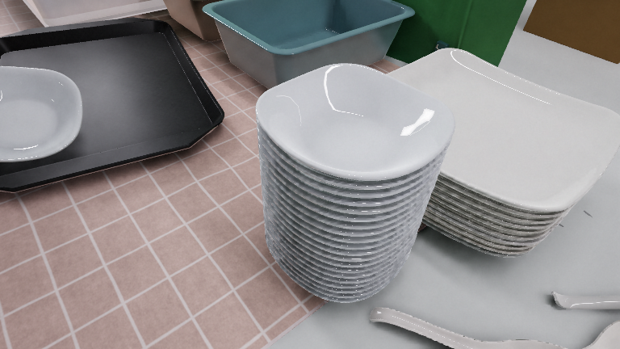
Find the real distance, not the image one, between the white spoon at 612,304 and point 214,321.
Estimated: 13.9 inches.
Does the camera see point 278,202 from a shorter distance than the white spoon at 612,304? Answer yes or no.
Yes
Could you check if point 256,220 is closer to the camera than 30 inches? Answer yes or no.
Yes
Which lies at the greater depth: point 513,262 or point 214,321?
Point 513,262 sits farther back.
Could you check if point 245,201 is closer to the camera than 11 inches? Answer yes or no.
No
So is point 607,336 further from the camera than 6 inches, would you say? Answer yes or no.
Yes
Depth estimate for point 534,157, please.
Somewhere near 14.0 inches.
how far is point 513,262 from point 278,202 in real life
I get 10.1 inches.
